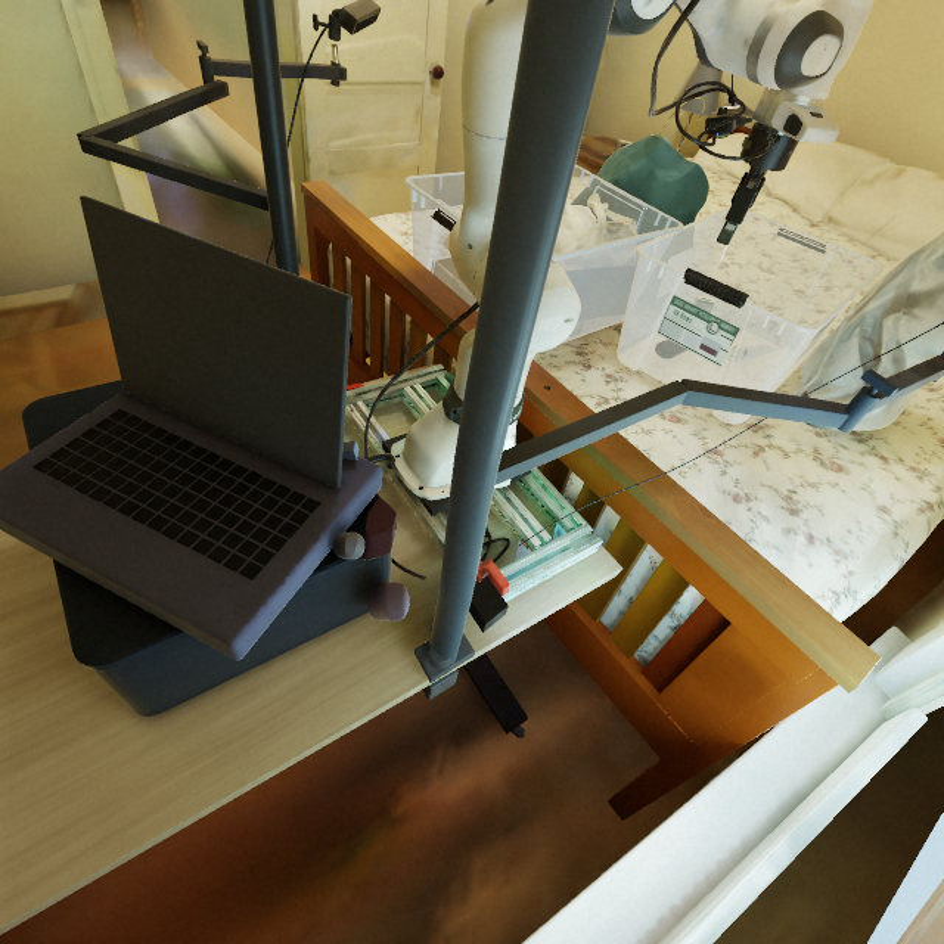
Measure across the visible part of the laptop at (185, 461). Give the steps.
Physical size ≈ 35.3 cm
Opposite edges: (132, 602), (261, 261)
Size in pixels = √((261 − 132)² + (602 − 261)²) = 365 px
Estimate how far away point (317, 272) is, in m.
1.578
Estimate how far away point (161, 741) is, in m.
0.662
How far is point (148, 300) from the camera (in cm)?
61.7
